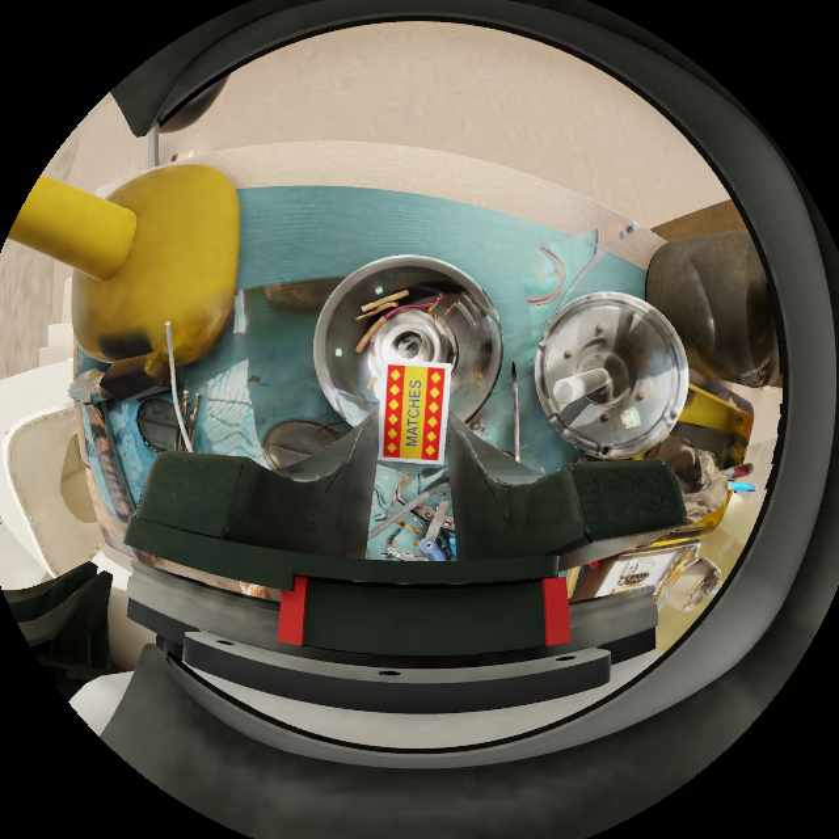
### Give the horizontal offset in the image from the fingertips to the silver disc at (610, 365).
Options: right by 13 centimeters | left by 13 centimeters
right by 13 centimeters

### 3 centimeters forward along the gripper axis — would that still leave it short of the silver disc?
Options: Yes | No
Yes

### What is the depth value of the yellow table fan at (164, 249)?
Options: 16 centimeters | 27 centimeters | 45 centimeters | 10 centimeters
16 centimeters

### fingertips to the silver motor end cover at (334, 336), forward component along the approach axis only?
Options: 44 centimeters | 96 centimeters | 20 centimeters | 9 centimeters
9 centimeters

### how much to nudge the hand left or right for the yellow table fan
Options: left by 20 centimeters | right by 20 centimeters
left by 20 centimeters

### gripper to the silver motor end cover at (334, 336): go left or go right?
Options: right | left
left

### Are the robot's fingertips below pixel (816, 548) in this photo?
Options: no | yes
no

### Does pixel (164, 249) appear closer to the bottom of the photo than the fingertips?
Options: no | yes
no

